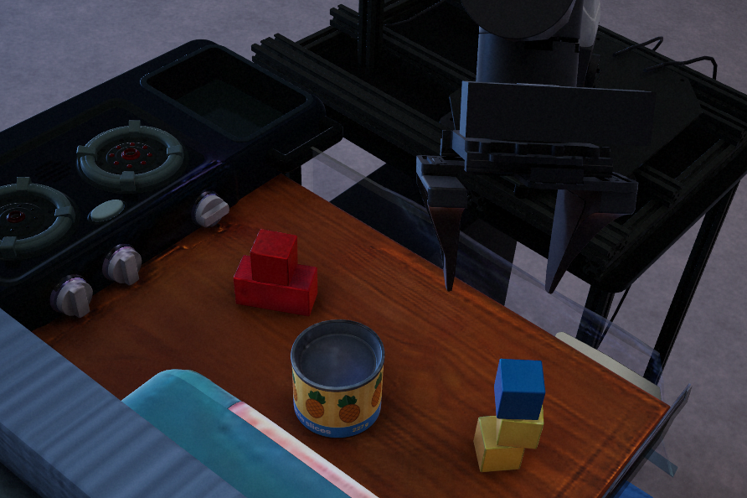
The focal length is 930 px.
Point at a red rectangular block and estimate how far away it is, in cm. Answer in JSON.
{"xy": [301, 288], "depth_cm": 72.7}
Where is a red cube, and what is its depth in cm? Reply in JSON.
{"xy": [280, 268], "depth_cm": 71.3}
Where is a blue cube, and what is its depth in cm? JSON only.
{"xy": [523, 403], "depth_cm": 61.2}
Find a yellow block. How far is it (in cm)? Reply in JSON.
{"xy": [528, 437], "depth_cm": 63.6}
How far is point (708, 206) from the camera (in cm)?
95.7
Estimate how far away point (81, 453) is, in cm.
27.4
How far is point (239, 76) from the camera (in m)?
0.925
